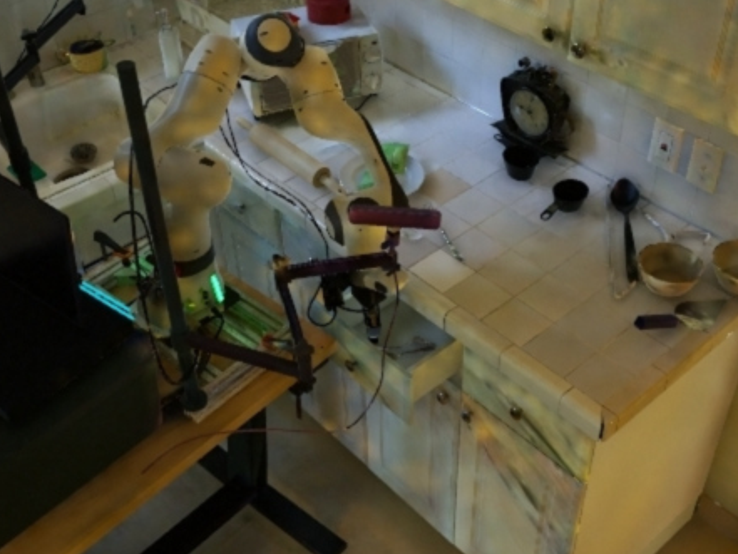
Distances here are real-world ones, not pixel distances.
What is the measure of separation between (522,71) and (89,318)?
1229mm

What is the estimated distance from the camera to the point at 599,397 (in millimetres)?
1864

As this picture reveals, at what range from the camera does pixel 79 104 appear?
2.853 m

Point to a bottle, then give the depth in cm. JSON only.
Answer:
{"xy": [166, 47], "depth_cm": 273.6}

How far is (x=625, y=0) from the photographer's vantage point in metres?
1.709

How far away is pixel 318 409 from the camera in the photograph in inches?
111.89

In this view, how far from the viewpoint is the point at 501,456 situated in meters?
2.160

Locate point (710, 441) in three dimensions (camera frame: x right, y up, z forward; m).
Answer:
(0.864, -0.415, 2.461)

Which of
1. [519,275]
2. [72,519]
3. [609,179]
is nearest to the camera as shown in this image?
[72,519]

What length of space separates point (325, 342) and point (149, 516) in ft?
3.256

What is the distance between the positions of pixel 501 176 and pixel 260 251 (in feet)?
2.246

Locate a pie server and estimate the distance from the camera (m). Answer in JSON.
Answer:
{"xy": [683, 313], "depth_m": 2.025}

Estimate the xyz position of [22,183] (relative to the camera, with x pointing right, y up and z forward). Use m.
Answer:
(-0.703, 0.190, 1.982)

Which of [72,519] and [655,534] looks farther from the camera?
[655,534]

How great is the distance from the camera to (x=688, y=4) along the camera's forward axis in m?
1.616

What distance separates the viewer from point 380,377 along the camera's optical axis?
2082mm

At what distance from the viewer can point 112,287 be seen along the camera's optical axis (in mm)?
2287

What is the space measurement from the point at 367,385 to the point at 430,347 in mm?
182

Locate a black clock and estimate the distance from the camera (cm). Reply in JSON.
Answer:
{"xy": [526, 114], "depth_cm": 242.1}

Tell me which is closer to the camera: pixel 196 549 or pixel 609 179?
pixel 609 179

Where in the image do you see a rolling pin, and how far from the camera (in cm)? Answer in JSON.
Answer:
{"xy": [320, 173], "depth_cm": 236.4}
